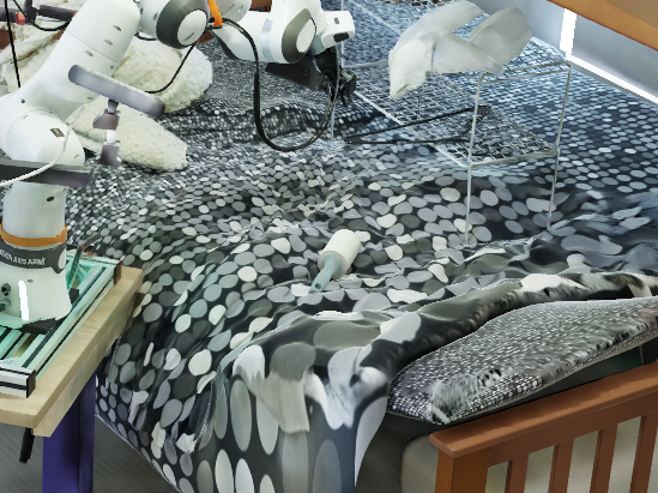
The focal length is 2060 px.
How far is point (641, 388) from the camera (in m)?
3.46
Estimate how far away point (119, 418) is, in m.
4.03
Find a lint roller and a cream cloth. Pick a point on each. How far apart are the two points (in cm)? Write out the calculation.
Lint roller: pixel (340, 246), depth: about 410.0 cm
Cream cloth: pixel (480, 55), depth: about 414.7 cm
Gap in the image plane: about 47.5 cm
Depth gap = 414.7 - 410.0 = 4.7 cm
Distance = sqrt(gap in the image plane^2 + depth gap^2) = sqrt(47.5^2 + 4.7^2) = 47.7 cm
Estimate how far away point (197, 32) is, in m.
3.65
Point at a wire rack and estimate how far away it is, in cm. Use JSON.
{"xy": [526, 157], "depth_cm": 432.5}
